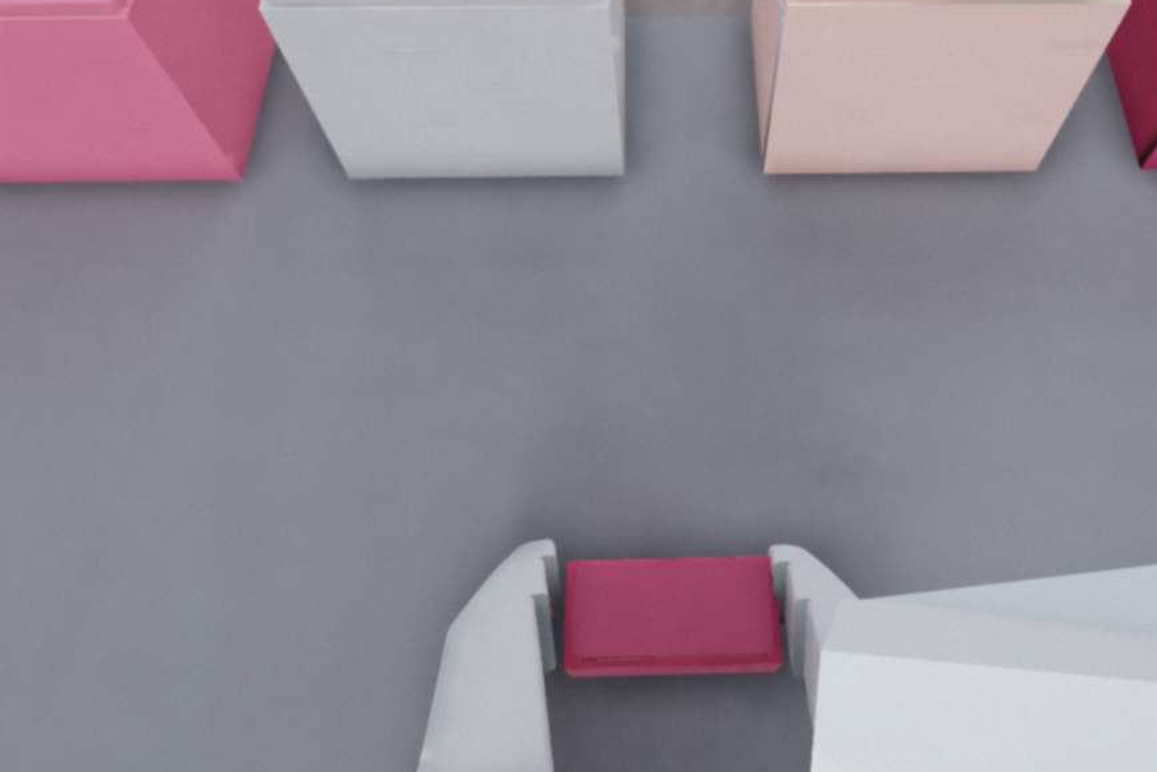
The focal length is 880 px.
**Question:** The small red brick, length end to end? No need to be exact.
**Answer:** Approximately 3 centimeters

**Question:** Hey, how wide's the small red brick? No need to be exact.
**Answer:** Approximately 2 centimeters

